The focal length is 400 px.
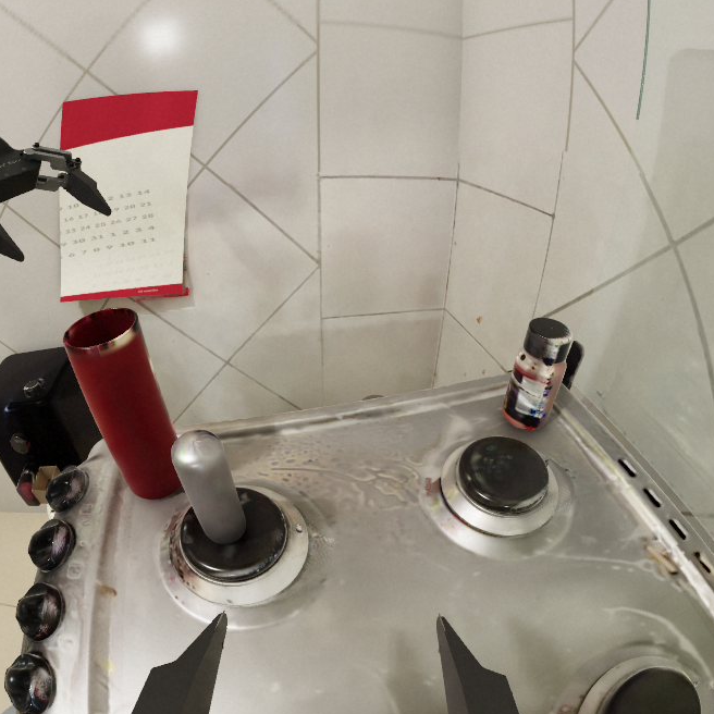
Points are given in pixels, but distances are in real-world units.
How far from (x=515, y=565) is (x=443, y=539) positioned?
0.059m

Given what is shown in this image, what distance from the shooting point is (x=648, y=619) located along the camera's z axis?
0.633ft

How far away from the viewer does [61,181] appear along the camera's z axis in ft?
0.876

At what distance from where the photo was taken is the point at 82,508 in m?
0.260

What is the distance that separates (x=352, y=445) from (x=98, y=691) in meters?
0.290

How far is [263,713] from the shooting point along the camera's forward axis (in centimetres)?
16.3

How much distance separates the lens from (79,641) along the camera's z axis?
0.170 meters

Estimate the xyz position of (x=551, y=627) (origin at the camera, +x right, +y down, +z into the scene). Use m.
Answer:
(0.133, 0.186, 0.206)

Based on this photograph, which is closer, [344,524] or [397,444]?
[344,524]

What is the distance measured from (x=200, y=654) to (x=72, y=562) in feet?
0.747

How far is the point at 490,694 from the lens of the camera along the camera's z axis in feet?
0.233

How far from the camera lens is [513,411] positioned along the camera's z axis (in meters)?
0.368

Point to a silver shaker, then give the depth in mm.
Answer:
[210,504], 203 mm

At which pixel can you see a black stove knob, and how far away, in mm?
(40, 604), 172 mm

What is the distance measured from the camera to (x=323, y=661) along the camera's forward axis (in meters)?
0.196

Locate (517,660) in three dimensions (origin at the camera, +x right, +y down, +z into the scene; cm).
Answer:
(10.4, 19.6, 19.0)

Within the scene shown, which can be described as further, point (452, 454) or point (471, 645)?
point (452, 454)

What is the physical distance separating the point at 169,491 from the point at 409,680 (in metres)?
0.230

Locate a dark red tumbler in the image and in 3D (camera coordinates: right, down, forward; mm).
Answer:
(113, 372), at (-154, 12, 219)

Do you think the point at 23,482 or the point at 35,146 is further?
the point at 23,482
